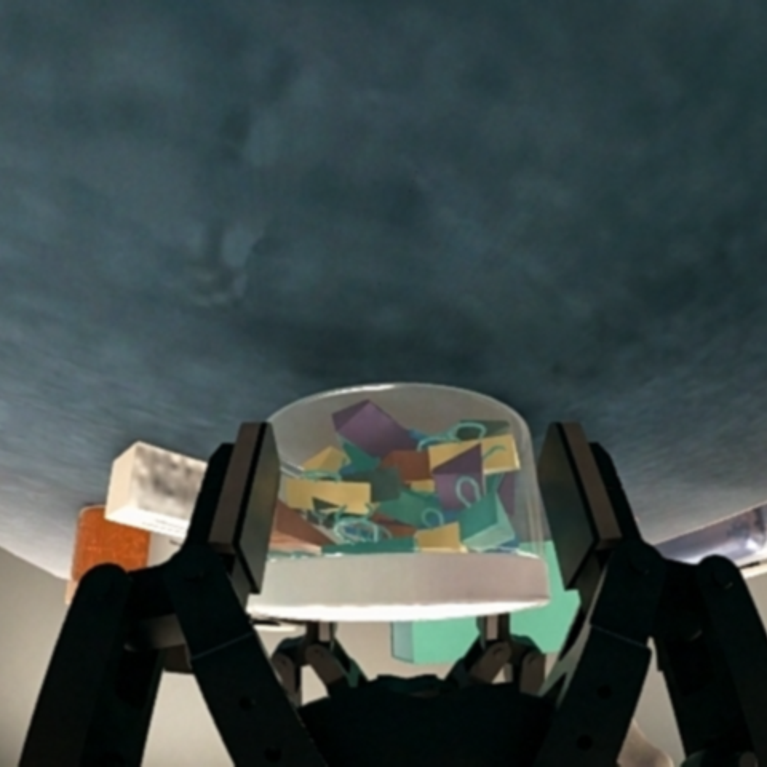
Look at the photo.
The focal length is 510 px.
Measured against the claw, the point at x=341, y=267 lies left.
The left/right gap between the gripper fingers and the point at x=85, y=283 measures 0.078 meters to the left.
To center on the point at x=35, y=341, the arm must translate left.
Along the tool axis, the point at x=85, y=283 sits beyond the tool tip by 0.007 meters.
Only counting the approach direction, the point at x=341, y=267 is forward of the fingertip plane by 0.009 meters.
